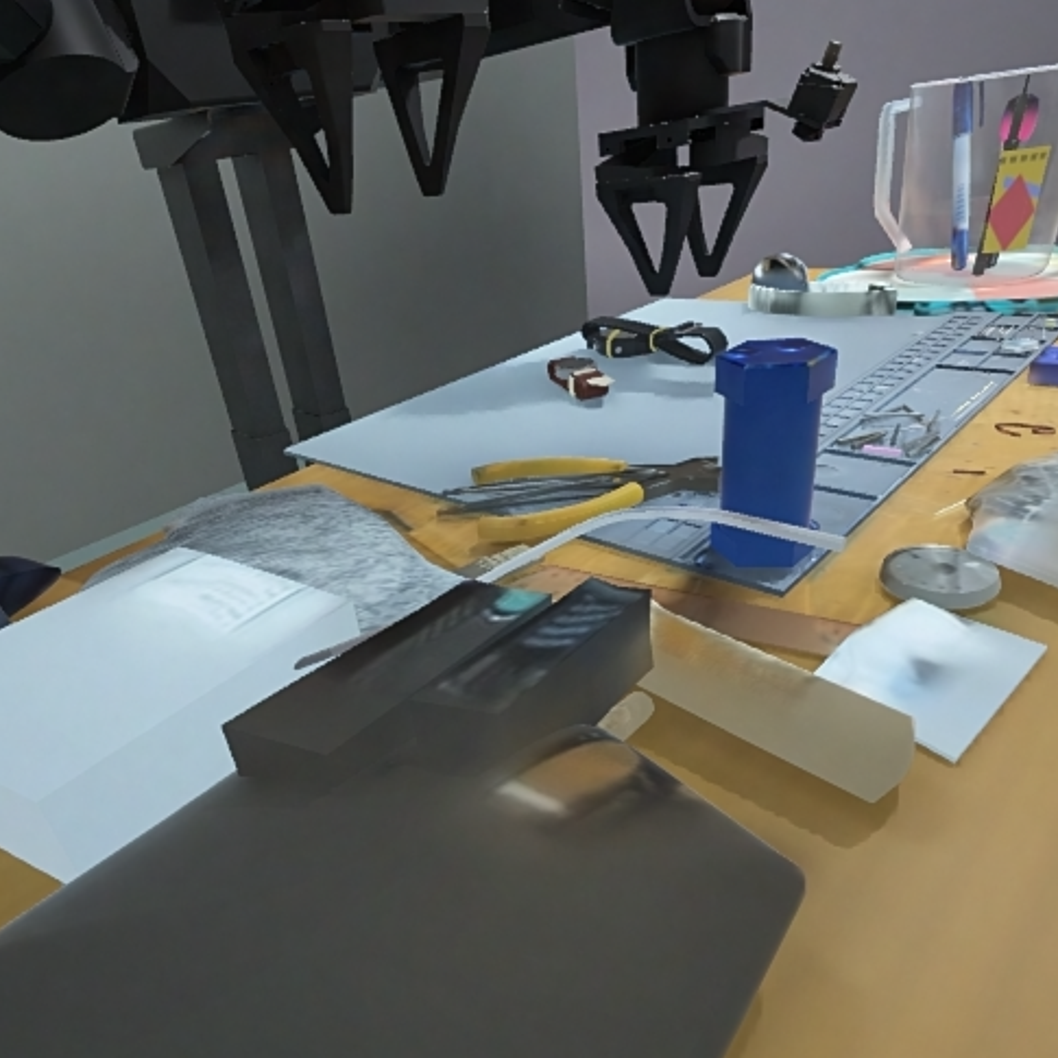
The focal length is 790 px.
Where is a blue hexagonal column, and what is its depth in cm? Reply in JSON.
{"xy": [766, 419], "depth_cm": 27.6}
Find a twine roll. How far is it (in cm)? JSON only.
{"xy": [882, 753], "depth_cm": 19.1}
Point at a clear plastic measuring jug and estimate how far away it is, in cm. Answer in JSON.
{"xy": [978, 208], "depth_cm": 58.6}
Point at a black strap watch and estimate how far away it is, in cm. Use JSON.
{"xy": [640, 337], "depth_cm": 57.5}
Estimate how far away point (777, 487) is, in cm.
28.8
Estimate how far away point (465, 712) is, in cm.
17.6
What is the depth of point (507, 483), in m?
0.397
